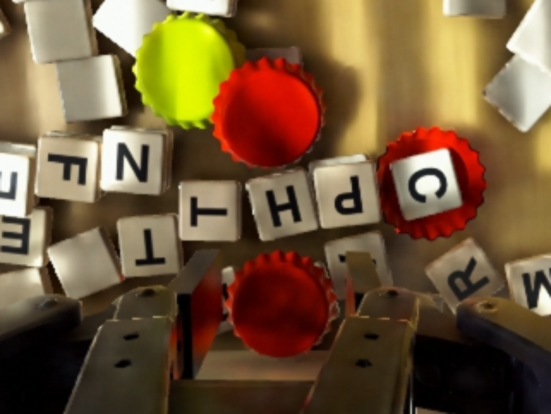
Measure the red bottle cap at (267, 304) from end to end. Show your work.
True span ≈ 3.4 cm
Endpoints: (224, 304), (334, 304)
Span in pixels = 334 − 224 = 110 px
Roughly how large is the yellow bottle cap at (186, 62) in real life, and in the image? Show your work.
True span ≈ 3.3 cm
Endpoints: (157, 116), (211, 18)
Span in pixels = √((211 − 157)² + (116 − 18)²) = 112 px
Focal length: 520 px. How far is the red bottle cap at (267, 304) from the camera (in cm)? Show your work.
Depth = focal length × true span / span in pixels = 520 × 3.4 / 110 = 16.1 cm
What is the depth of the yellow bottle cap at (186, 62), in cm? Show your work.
Depth = focal length × true span / span in pixels = 520 × 3.3 / 112 = 15.3 cm
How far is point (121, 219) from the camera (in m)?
0.163
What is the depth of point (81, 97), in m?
0.159
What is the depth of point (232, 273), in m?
0.165
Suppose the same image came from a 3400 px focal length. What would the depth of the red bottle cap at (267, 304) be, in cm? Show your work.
Depth = focal length × true span / span in pixels = 3400 × 3.4 / 110 = 105.1 cm
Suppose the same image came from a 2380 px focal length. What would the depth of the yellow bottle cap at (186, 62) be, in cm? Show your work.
Depth = focal length × true span / span in pixels = 2380 × 3.3 / 112 = 70.1 cm
